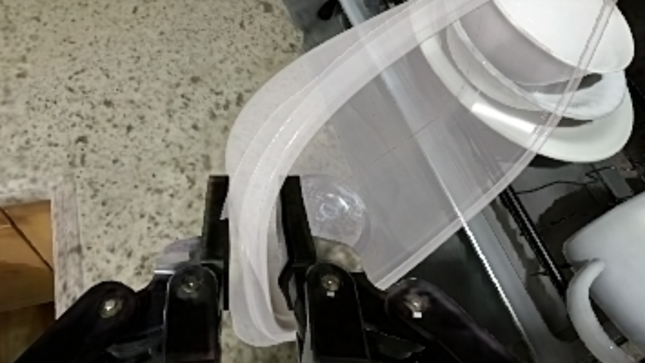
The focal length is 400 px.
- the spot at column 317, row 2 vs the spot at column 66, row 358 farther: The spot at column 317, row 2
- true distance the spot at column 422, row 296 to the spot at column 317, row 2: 421 mm
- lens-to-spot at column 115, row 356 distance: 91 mm
